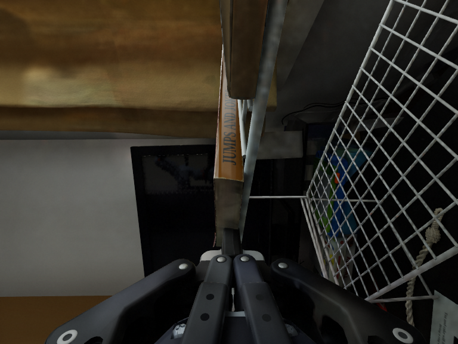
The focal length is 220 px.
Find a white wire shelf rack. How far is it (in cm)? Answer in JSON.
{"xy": [411, 275], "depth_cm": 24.2}
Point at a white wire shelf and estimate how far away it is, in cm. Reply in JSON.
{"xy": [278, 12], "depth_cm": 6.4}
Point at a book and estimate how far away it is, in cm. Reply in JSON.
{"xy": [244, 38], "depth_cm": 7.0}
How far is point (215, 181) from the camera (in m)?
0.117
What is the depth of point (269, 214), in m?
1.056
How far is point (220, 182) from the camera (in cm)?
11.7
